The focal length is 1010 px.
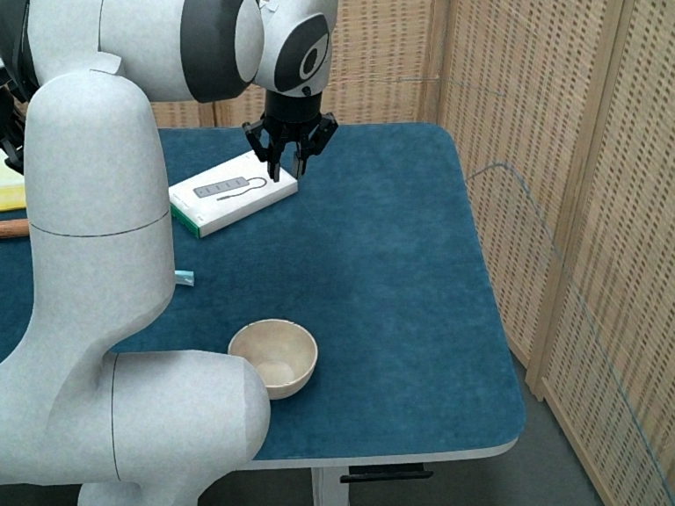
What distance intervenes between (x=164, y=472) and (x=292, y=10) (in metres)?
0.567

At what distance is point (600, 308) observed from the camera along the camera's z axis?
74.93 inches

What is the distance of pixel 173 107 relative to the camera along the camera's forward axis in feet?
7.090

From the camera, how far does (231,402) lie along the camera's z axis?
2.764 ft

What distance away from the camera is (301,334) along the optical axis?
1358mm

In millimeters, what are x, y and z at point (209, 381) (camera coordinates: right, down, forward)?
(-107, 107, 846)

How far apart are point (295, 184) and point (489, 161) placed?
66.6cm

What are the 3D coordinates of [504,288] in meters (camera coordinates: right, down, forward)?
(0.375, 0.080, 2.272)

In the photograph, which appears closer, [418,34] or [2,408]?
[2,408]

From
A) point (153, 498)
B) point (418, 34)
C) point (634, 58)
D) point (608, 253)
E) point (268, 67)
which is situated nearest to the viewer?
point (153, 498)

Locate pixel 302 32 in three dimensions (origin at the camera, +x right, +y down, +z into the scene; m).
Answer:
(-0.040, -0.253, 1.161)

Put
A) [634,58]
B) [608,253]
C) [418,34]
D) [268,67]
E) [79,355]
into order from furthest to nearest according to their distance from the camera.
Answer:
[418,34] > [608,253] > [634,58] > [268,67] > [79,355]

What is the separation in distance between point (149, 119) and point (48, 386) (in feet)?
0.750

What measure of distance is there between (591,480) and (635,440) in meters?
0.229

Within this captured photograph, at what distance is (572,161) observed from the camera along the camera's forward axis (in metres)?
1.892

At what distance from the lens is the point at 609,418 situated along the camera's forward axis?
1.949 m

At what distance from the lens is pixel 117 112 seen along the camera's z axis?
73.4 centimetres

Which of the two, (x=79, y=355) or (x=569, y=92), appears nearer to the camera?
(x=79, y=355)

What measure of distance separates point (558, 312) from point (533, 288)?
9.8 centimetres

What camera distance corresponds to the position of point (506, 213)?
85.39 inches

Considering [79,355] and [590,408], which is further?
[590,408]

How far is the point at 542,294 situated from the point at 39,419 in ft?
4.850

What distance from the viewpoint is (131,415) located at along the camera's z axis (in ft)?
2.718
